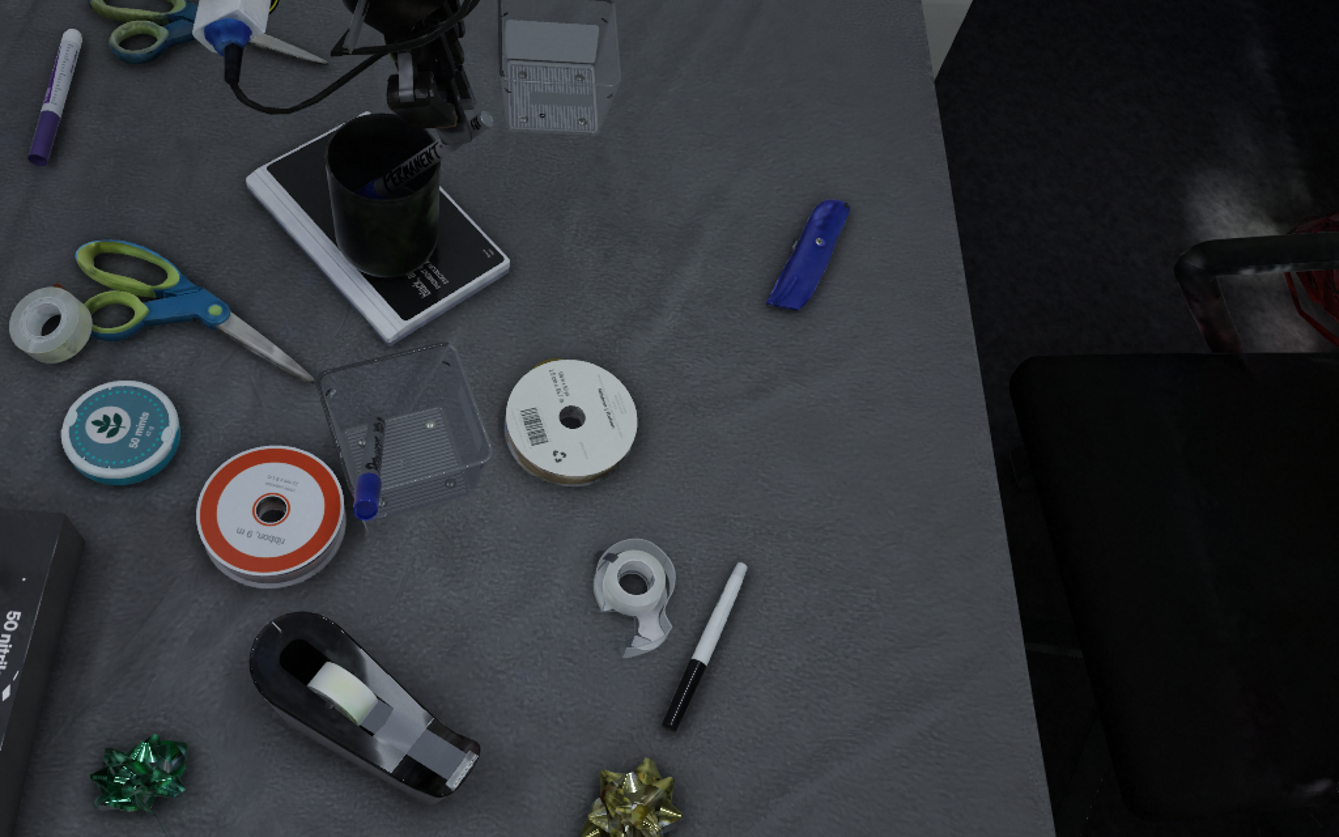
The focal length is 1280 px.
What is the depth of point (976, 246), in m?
2.087
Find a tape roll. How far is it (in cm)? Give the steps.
Pixel: (24, 328)
Edge pixels: (20, 300), (80, 350)
Size in the image = √((80 - 20)² + (350 - 300)²) = 78 px
Real size ≈ 5.7 cm
Distance = focal length × real size / size in the image = 1280 × 5.7 / 78 = 93.5 cm
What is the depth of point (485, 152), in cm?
110.4
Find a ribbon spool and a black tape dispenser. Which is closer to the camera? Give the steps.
Ribbon spool: pixel (300, 497), depth ≈ 90.2 cm
Black tape dispenser: pixel (385, 739), depth ≈ 80.3 cm
Depths: 80.3 < 90.2
Closer to the camera: black tape dispenser
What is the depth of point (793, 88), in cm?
120.1
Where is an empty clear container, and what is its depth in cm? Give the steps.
Pixel: (581, 76)
Edge pixels: (499, 68), (621, 68)
Size in the image = 621 - 499 = 122 px
Real size ≈ 10.1 cm
Distance = focal length × real size / size in the image = 1280 × 10.1 / 122 = 106.0 cm
